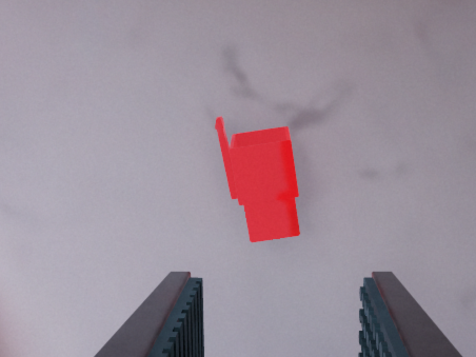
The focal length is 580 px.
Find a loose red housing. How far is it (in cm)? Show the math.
Location: (248, 160)
Endpoints: (252, 131), (268, 239)
Span in the image = sqrt((268 - 252)^2 + (239 - 131)^2) = 109 px
True span: about 3.2 cm
Depth = focal length * true span / span in the image = 580 * 3.2 / 109 = 17.0 cm
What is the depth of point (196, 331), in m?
0.12
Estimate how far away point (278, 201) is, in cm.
16.2
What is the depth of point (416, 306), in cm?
11.2
